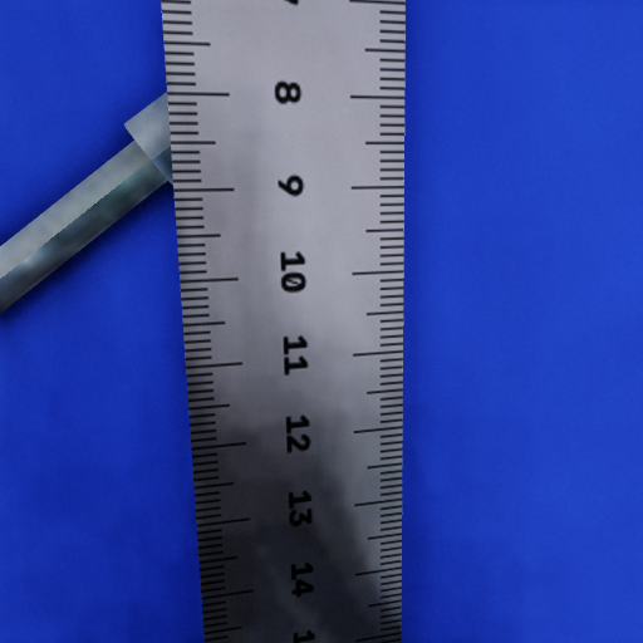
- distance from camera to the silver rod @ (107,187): 9.3 cm
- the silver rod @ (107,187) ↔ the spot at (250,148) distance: 3.8 cm
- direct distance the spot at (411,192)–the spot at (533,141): 2.4 cm
